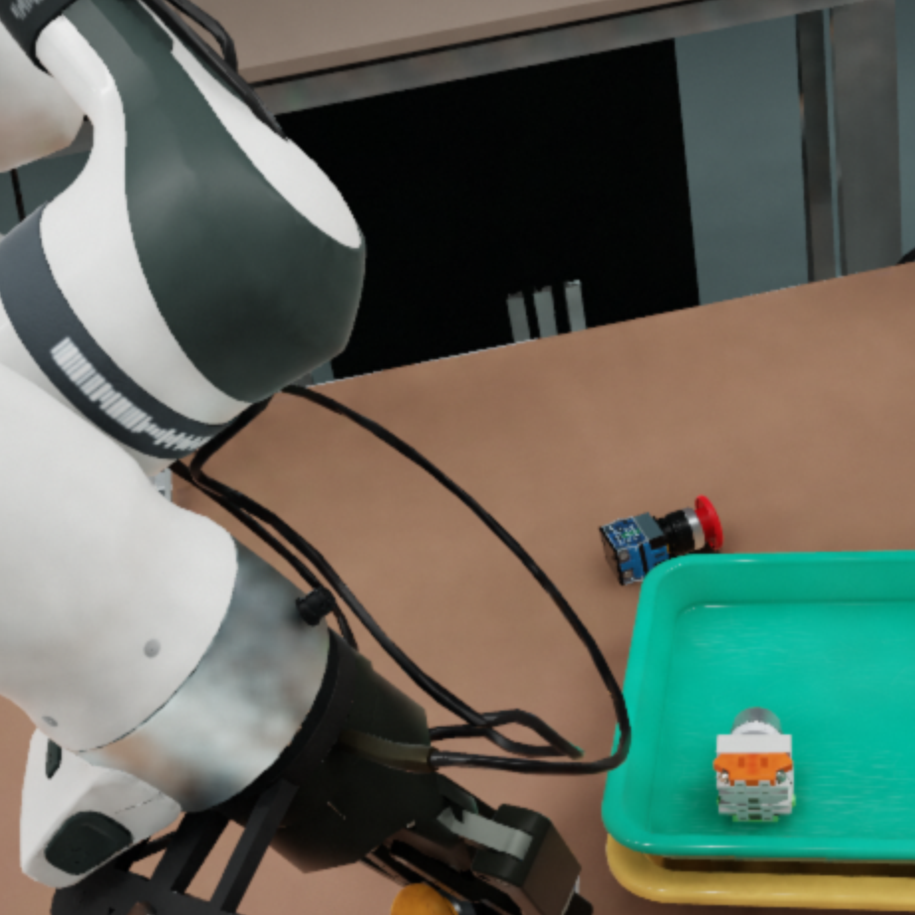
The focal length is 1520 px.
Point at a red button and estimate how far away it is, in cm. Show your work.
Location: (638, 546)
Edges: (605, 556), (720, 524)
Span in the image = √((720 - 605)² + (556 - 524)²) = 119 px
True span ≈ 8.1 cm
Depth = focal length · true span / span in the image = 1520 · 8.1 / 119 = 103.5 cm
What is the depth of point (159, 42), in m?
0.510
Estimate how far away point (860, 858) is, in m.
0.718
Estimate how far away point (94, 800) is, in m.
0.499
